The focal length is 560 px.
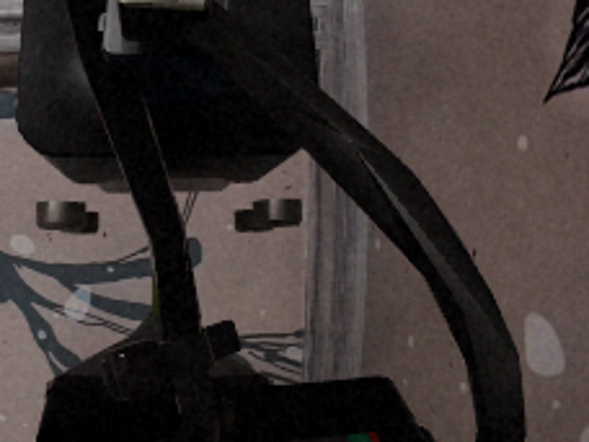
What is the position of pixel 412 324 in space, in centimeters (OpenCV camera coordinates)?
(8.4, 7.3, 38.9)

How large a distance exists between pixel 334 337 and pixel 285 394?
385mm

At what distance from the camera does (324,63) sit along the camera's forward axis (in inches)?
16.28

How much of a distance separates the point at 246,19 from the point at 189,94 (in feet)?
0.048

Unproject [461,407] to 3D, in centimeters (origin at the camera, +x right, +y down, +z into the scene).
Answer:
(10.9, 11.7, 33.6)

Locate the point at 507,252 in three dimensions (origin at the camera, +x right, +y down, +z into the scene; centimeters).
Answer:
(11.5, 1.9, 28.9)

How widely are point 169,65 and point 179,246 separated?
15 mm

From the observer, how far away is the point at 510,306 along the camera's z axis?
0.290 meters

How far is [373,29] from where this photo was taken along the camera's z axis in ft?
1.304

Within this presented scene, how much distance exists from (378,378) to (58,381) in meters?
0.063

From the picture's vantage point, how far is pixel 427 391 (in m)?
0.372

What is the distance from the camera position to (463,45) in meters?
0.300

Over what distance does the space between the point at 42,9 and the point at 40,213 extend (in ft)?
0.071

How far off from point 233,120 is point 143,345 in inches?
0.93

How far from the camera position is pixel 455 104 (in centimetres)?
31.6

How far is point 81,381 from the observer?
0.327ft

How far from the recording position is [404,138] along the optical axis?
378 millimetres

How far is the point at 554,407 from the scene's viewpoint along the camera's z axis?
261 millimetres
